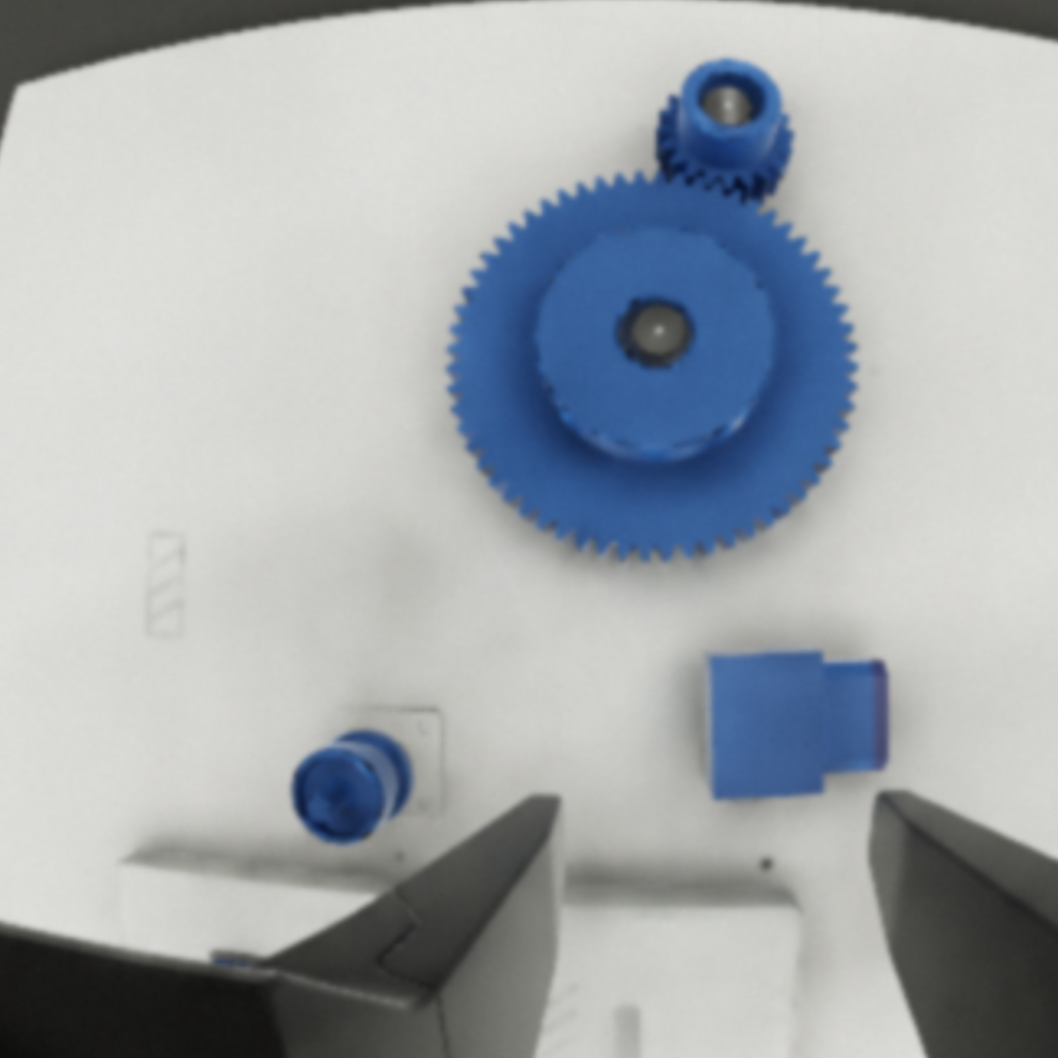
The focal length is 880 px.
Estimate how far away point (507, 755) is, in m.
0.137
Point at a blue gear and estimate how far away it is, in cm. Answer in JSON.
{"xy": [716, 145], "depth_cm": 12.1}
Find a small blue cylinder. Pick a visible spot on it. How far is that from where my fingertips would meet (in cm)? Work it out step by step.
Where the fingertips would meet: pixel (719, 834), depth ≈ 10.9 cm
Small blue cylinder: pixel (331, 804), depth ≈ 10.3 cm
Ahead = object depth - fingertip depth = 10.3 - 10.9 = -0.6 cm
Right of the fingertips ≈ -4.9 cm
Down from the fingertips ≈ -0.4 cm
Total distance = √(ahead² + right² + down²) = √((-0.6)² + (-4.9)² + (-0.4)²) = 5.0 cm
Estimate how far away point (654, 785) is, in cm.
13.6
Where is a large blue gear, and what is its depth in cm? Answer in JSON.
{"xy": [638, 452], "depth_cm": 12.0}
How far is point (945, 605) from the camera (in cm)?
13.6
